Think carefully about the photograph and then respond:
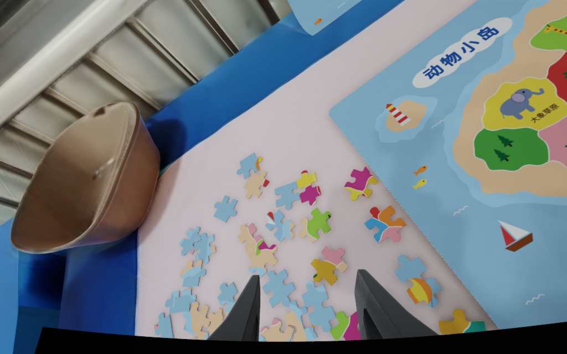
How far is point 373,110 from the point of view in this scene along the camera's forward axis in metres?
0.321

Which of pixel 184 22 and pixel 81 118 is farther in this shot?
pixel 81 118

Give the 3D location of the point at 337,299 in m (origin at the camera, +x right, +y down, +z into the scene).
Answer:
(0.044, 0.100, 0.261)

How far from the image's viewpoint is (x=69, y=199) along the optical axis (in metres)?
0.504

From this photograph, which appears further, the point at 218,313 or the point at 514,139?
the point at 218,313

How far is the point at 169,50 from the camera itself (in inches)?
18.91

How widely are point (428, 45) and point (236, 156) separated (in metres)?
0.242

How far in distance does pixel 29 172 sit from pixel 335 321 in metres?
0.590

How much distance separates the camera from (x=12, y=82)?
17.82 inches

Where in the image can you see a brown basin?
(107,180)

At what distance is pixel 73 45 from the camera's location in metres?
0.434

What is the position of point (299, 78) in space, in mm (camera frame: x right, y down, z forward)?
(20, -123, 402)

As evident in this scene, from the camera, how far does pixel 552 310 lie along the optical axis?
19.4 cm

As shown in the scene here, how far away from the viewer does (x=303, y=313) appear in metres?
0.268

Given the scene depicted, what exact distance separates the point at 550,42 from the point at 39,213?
643 mm

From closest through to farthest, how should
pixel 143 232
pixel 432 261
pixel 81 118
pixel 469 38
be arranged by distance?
pixel 432 261 < pixel 469 38 < pixel 143 232 < pixel 81 118

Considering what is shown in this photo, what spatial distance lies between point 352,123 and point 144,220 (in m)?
0.295

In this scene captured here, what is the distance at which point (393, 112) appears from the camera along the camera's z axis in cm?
30.9
